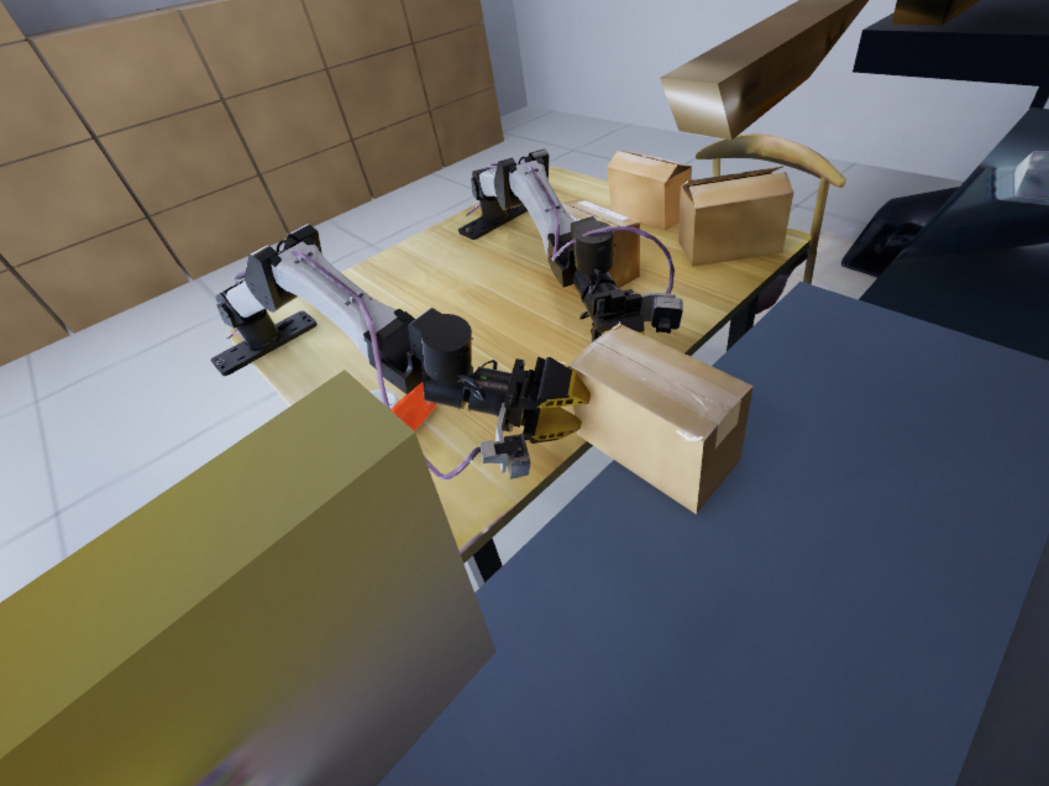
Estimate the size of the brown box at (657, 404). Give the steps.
Physical size ≈ 23.5 cm
Edge pixels: (579, 353), (740, 460)
Size in pixels = √((740 − 579)² + (460 − 353)²) = 193 px
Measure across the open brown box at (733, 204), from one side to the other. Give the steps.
Physical size ≈ 17.3 cm
Edge pixels: (729, 174), (742, 259)
Size in pixels = √((742 − 729)² + (259 − 174)²) = 86 px
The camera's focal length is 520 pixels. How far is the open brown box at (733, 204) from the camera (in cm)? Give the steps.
Distance from the camera = focal length × physical size ÷ size in pixels = 520 × 17.3 ÷ 86 = 104.6 cm
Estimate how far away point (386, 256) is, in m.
1.281
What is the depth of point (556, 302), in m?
1.046
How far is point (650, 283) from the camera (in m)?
1.054
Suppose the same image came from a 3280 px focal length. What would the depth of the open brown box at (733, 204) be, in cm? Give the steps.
Distance from the camera = focal length × physical size ÷ size in pixels = 3280 × 17.3 ÷ 86 = 659.8 cm
